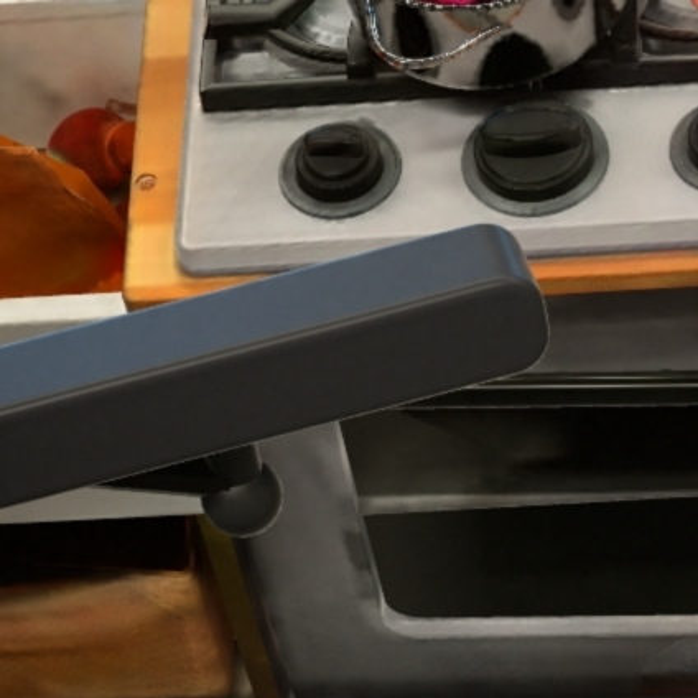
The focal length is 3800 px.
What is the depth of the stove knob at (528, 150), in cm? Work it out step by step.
Actual size ≈ 4.9 cm
Endpoints: (472, 150), (594, 150)
Size in the image = 594 − 472 = 122 px
Depth = focal length × actual size / size in the image = 3800 × 4.9 / 122 = 152.6 cm
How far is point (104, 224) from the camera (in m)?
1.589
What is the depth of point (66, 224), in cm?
159.0
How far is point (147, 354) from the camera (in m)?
0.973
